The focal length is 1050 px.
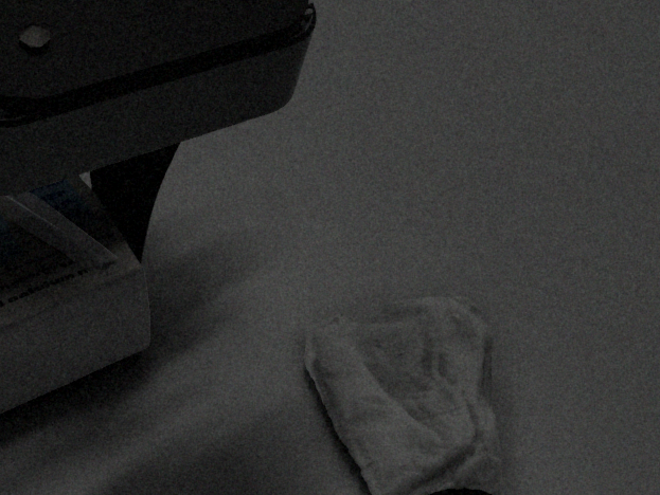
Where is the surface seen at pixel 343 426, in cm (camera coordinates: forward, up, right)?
(32.2, -5.6, 0.4)

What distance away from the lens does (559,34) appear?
491 mm

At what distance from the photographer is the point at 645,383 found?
0.354m

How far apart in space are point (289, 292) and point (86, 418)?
8.6 cm

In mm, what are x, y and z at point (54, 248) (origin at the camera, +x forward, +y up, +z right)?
(308, 0, -82)

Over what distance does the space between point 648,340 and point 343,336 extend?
108mm

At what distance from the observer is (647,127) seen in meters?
0.450

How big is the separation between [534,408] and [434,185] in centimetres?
10.7

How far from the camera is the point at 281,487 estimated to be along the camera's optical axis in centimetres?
31.1

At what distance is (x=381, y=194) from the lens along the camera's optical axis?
1.334 ft

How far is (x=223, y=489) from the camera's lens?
1.013ft

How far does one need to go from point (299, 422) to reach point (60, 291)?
0.086 metres

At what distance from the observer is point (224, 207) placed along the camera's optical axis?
0.393 m

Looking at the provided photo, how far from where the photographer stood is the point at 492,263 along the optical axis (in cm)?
38.6

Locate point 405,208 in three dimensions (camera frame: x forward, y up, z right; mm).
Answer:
(402, 14, 28)

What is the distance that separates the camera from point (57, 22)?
0.204 m
